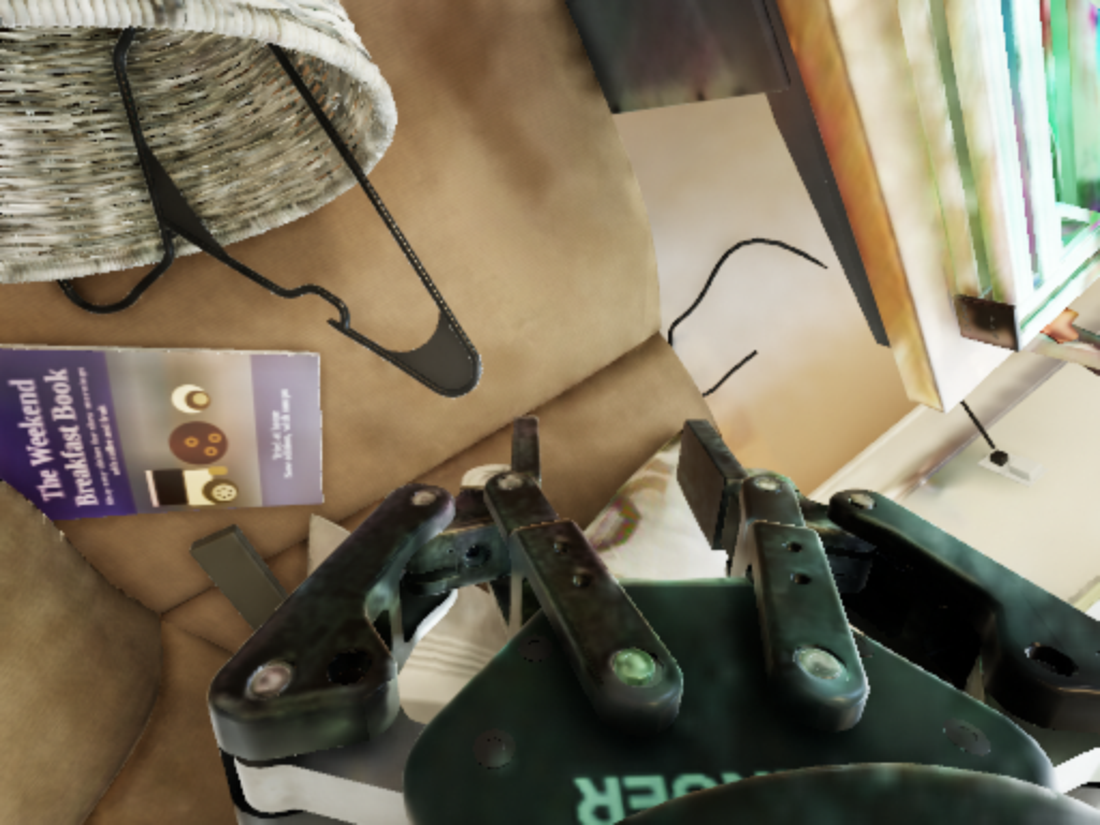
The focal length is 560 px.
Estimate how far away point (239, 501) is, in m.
0.513
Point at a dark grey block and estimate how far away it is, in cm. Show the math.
Location: (239, 576)
Edge pixels: (219, 590), (260, 556)
Size in the image = √((260 − 219)² + (590 − 556)²) = 53 px
True size ≈ 4.8 cm
Distance = focal length × true size / size in the image = 560 × 4.8 / 53 = 50.7 cm
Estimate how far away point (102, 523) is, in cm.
48.7
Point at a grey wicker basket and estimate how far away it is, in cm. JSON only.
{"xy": [286, 155], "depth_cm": 38.6}
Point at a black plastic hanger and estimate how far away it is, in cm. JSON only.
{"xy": [452, 349], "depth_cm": 38.9}
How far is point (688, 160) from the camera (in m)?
1.057
